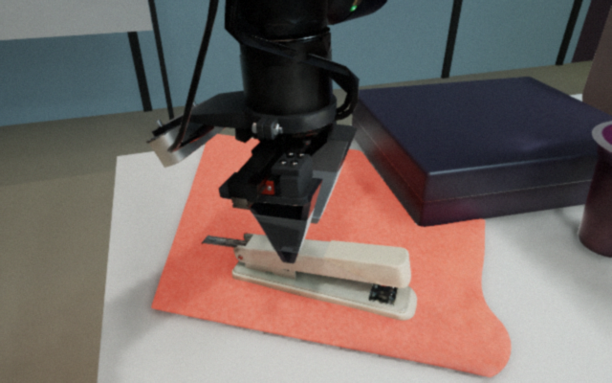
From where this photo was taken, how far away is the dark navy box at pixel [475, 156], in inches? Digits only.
17.9
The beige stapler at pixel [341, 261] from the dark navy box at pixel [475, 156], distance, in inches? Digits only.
8.0
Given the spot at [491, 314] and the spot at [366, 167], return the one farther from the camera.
spot at [366, 167]
